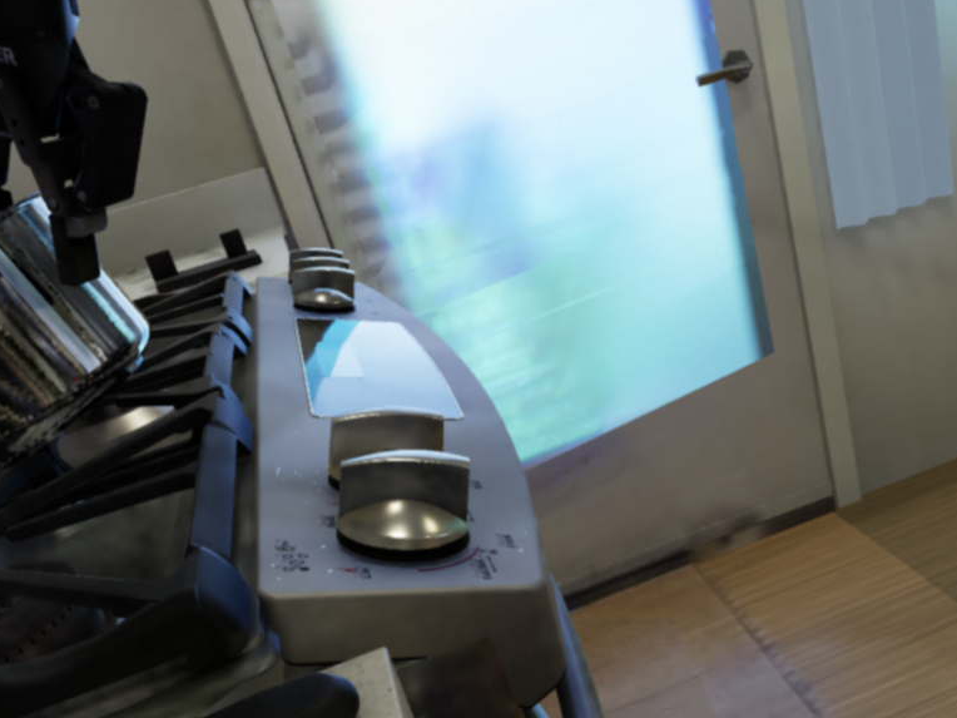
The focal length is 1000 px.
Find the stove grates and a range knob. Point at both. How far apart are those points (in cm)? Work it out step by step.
Stove grates: at (209, 624), depth ~ 33.9 cm
Range knob: at (402, 524), depth ~ 38.8 cm
Gap across the image ~ 6.5 cm
Depth gap = 38.8 - 33.9 = 4.9 cm
Straight-line distance = sqrt(gap across the image**2 + depth gap**2) = sqrt(6.5**2 + 4.9**2) = 8.1 cm
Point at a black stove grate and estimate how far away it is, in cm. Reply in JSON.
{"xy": [229, 285], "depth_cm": 94.7}
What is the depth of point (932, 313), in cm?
209.6
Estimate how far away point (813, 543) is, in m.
2.069
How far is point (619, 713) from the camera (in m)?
1.735
